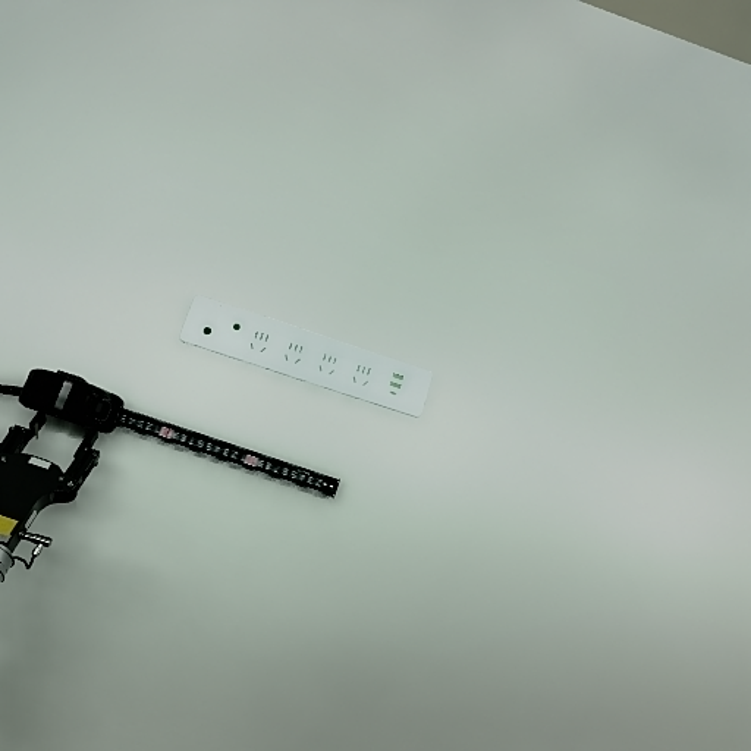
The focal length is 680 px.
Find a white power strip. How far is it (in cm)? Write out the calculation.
Location: (209, 335)
Endpoints: (186, 316), (426, 395)
Apparent size = sqrt((426 - 186)**2 + (395 - 316)**2) = 253 px
Real size ~ 29.7 cm
Depth = focal length * real size / apparent size = 680 * 29.7 / 253 = 79.8 cm
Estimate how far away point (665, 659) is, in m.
0.797
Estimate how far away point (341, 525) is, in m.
0.777
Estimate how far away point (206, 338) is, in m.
0.790
